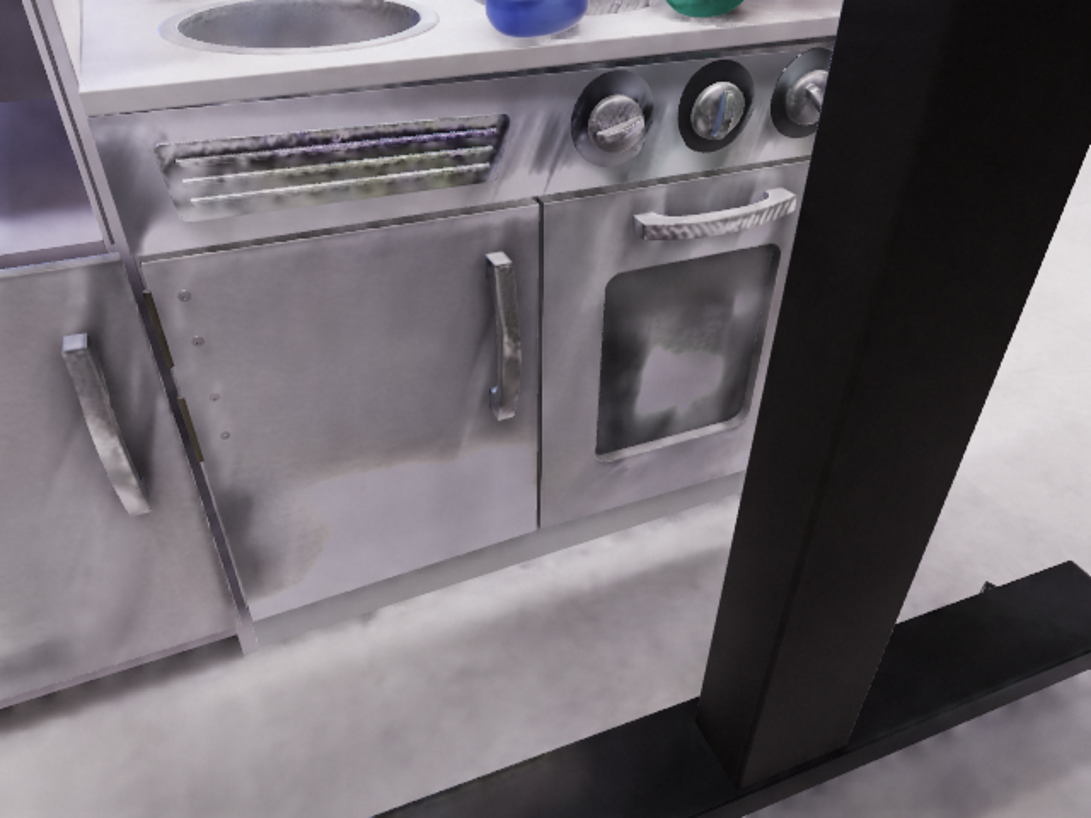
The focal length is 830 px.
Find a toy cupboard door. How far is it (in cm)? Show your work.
Pixel: (345, 469)
Endpoints: (191, 439), (536, 387)
Span in the image = sqrt((536 - 191)^2 + (439 - 387)^2) = 349 px
Real span: about 23.5 cm
Depth = focal length * real span / span in the image = 830 * 23.5 / 349 = 55.9 cm
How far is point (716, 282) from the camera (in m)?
0.633
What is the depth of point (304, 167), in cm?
44.5
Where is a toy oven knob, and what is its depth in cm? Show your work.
Pixel: (721, 101)
Endpoints: (695, 132), (739, 88)
Span in the image = sqrt((739 - 695)^2 + (132 - 88)^2) = 62 px
Real span: about 3.8 cm
Depth = focal length * real span / span in the image = 830 * 3.8 / 62 = 50.9 cm
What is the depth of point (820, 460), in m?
0.338
